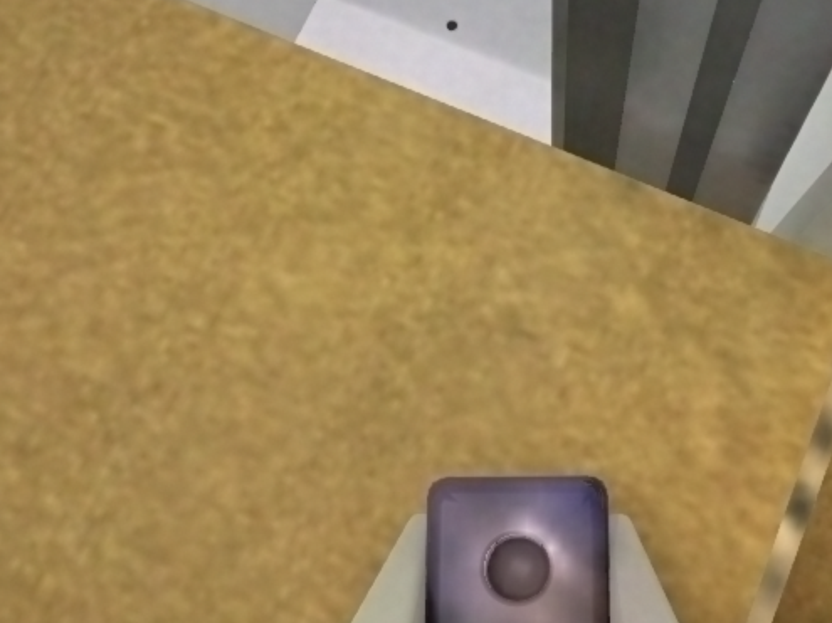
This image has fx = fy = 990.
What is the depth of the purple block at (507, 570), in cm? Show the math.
Actual size ≈ 3.3 cm
Edges: (426, 570), (608, 570)
Size in the image = 608 − 426 = 182 px
Distance = focal length × actual size / size in the image = 990 × 3.3 / 182 = 18.0 cm
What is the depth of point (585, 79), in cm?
30.5
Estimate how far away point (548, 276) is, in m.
0.274
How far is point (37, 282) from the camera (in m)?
0.273
